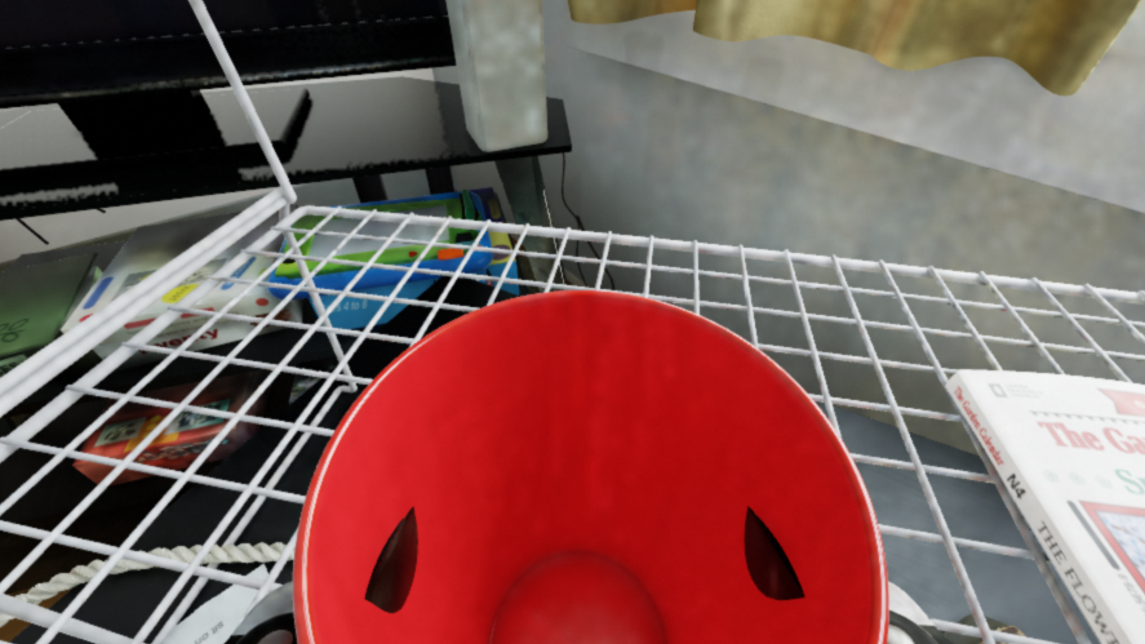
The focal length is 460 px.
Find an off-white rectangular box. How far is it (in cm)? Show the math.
Location: (510, 114)
Edges: (454, 56), (544, 51)
Apparent span = √((544 - 454)² + (56 - 51)²) = 90 px
Physical span ≈ 12.1 cm
Depth = focal length · physical span / apparent span = 460 · 12.1 / 90 = 61.8 cm
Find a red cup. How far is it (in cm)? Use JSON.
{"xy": [540, 425], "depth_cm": 11.4}
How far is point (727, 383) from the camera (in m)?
0.088
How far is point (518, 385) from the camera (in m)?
0.104
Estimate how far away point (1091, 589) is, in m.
0.136
